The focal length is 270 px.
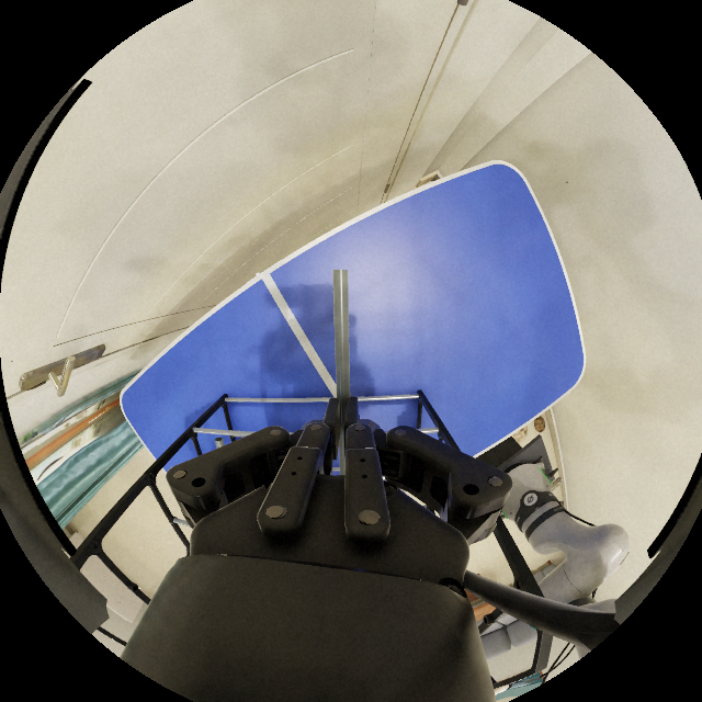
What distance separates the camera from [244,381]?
515 mm

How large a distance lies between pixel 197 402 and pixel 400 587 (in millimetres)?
621

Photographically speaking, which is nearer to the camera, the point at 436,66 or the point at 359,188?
the point at 436,66

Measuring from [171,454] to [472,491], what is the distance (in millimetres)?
399

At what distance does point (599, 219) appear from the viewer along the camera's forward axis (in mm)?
397

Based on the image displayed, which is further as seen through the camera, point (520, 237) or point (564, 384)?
point (564, 384)

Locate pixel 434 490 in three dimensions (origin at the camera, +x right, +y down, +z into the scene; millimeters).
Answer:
(35, 58, 96)

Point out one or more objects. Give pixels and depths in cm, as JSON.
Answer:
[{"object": "black rack", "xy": [113, 513], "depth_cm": 16.8}]

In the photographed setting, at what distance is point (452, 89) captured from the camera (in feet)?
1.039

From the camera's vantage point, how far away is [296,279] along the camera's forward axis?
0.466 metres

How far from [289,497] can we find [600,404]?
1.279 meters

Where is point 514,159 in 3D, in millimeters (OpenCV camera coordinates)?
(492, -574, 540)

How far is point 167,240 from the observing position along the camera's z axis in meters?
0.338

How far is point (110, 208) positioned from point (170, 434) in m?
0.569

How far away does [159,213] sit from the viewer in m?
0.265

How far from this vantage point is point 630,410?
558 millimetres

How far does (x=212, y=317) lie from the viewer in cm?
48.3

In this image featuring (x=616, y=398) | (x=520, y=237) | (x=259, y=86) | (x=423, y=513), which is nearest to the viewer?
(x=423, y=513)
